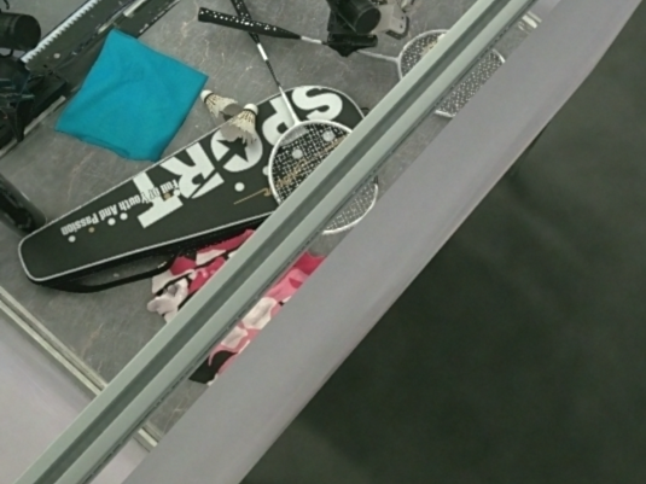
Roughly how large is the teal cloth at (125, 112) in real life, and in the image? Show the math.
Real size ≈ 23.0 cm
Opposite edges: (107, 148), (158, 51)
Size in pixels = sqrt((158 - 107)^2 + (148 - 51)^2) = 110 px
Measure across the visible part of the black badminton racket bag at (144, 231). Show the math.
Real size ≈ 47.4 cm
Opposite edges: (48, 287), (269, 160)
Size in pixels = sqrt((269 - 48)^2 + (287 - 160)^2) = 255 px
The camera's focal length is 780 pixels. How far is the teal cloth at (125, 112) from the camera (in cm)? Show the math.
Depth = focal length * real size / size in pixels = 780 * 23.0 / 110 = 163.1 cm
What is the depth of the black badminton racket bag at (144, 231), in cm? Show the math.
Depth = focal length * real size / size in pixels = 780 * 47.4 / 255 = 145.0 cm
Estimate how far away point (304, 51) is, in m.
1.649
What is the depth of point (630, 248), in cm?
239.2
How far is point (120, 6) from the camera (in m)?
1.640
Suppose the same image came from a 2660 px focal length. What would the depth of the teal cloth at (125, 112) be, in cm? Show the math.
Depth = focal length * real size / size in pixels = 2660 * 23.0 / 110 = 556.2 cm
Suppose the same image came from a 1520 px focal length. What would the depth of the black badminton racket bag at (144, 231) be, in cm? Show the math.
Depth = focal length * real size / size in pixels = 1520 * 47.4 / 255 = 282.5 cm
